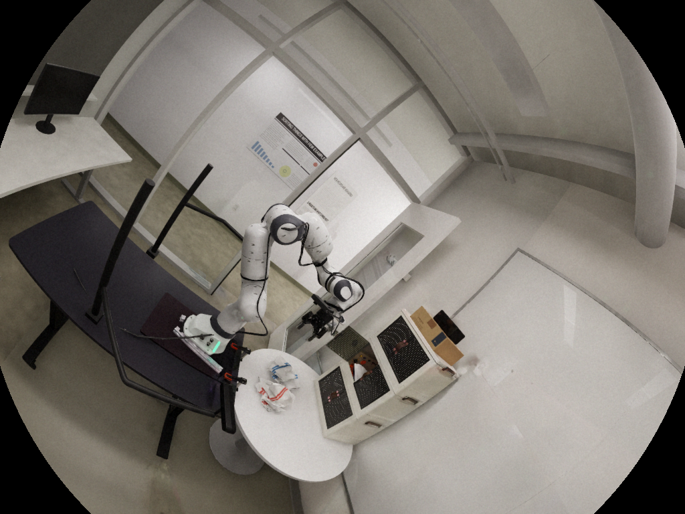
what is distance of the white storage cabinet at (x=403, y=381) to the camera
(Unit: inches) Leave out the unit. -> 44.4
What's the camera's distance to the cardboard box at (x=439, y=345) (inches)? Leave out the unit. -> 44.3
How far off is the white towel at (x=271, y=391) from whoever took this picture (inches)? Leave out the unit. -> 44.5
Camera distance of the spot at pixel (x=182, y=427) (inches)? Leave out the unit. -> 45.0
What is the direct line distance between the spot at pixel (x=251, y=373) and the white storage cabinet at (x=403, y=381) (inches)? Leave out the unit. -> 32.3
